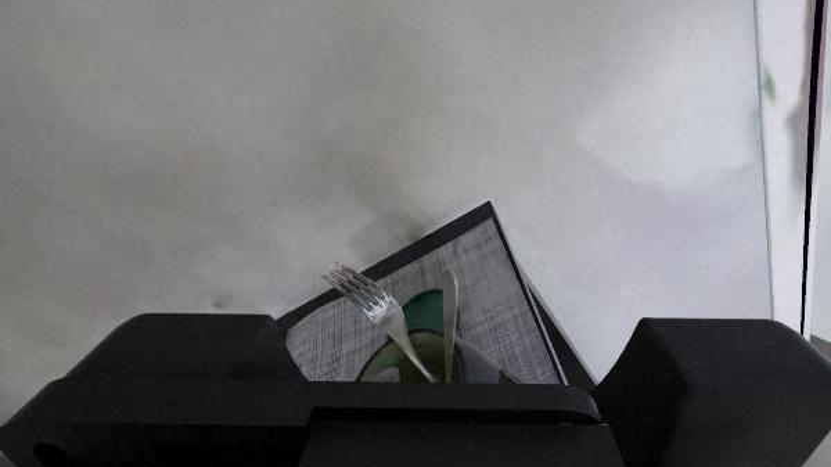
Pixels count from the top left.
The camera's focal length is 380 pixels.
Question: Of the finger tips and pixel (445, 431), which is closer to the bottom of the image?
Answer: Pixel (445, 431) is nearer the bottom of the image than the finger tips.

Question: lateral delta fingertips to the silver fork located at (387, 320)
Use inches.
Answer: That's 1.7 inches to the left.

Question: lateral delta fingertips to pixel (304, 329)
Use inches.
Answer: That's 7.7 inches to the left.

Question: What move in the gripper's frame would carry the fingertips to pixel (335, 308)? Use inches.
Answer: In the tool frame, the offset from the fingertips to pixel (335, 308) is 5.9 inches to the left, 8.4 inches down and 11.3 inches forward.

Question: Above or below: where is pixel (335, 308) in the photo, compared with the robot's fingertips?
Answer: In the photo, pixel (335, 308) is above the robot's fingertips.

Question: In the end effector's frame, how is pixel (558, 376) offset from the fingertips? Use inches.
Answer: The gripper should go 3.4 inches to the right, 4.7 inches down and 4.0 inches forward.

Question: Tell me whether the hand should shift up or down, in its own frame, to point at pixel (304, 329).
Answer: Move the gripper down.

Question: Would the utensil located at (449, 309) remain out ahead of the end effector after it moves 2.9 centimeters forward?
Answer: yes

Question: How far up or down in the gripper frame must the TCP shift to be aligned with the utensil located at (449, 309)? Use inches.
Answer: You'd move 0.7 inches down.

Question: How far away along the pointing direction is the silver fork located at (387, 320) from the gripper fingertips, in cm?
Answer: Roughly 9.0 centimeters.

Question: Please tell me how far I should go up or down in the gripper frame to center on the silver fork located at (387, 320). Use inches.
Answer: The gripper should go 2.1 inches down.

